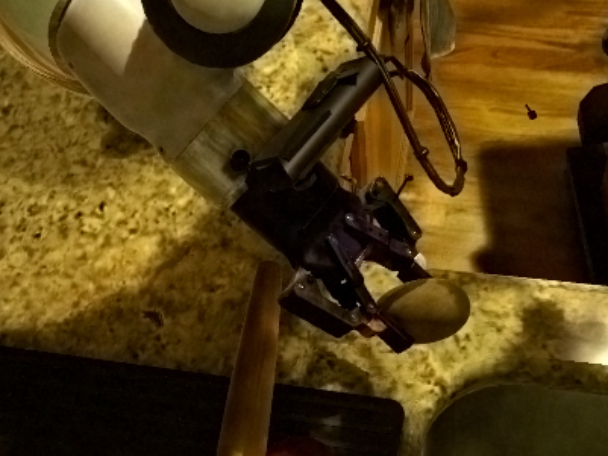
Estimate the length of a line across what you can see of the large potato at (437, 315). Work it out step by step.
Actual size ~ 5.7 cm
Edge pixels: (404, 283), (456, 333)
Apparent size = sqrt((456 - 404)**2 + (333 - 283)**2) = 72 px
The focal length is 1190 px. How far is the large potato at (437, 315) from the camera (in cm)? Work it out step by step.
Depth = focal length * actual size / apparent size = 1190 * 5.7 / 72 = 94.2 cm
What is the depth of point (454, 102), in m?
2.351
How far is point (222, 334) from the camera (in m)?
1.069
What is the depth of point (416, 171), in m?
2.274
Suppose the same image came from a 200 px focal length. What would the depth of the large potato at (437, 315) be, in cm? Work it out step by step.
Depth = focal length * actual size / apparent size = 200 * 5.7 / 72 = 15.8 cm
